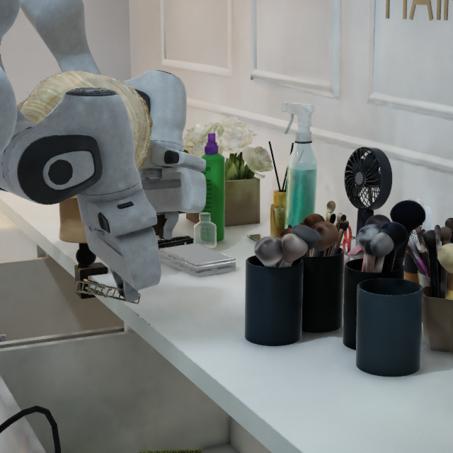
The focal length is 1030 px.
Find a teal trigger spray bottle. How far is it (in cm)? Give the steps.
Pixel: (304, 172)
Endpoints: (286, 184), (317, 185)
Apparent size = √((317 − 286)² + (185 − 184)²) = 31 px
Actual size ≈ 5.5 cm
Distance = focal length × actual size / apparent size = 1030 × 5.5 / 31 = 182.7 cm
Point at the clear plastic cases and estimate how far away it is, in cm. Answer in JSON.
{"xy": [196, 265], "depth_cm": 165.6}
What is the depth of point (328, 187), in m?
2.165
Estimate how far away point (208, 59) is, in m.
2.716
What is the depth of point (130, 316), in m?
1.501
